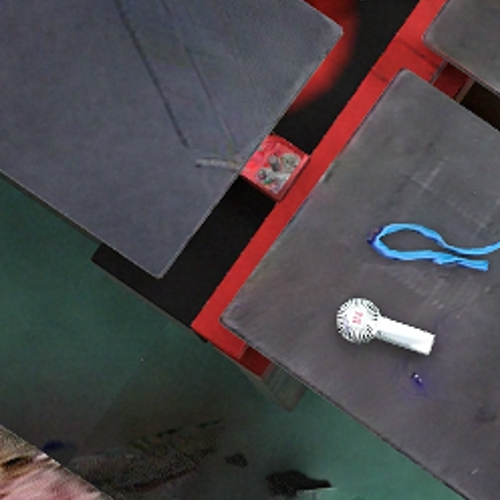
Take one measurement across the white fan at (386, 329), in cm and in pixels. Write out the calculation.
Real span: about 13.6 cm
Endpoints: (339, 314), (431, 345)
Span in pixels = sqrt((431 - 339)^2 + (345 - 314)^2) = 97 px
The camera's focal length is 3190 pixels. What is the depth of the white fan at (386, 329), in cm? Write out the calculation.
Distance from the camera = focal length * real span / span in pixels = 3190 * 13.6 / 97 = 447.3 cm
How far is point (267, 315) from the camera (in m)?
4.496
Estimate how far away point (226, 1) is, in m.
4.590
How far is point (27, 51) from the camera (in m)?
4.591
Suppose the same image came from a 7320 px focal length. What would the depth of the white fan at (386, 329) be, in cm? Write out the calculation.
Distance from the camera = focal length * real span / span in pixels = 7320 * 13.6 / 97 = 1026.3 cm
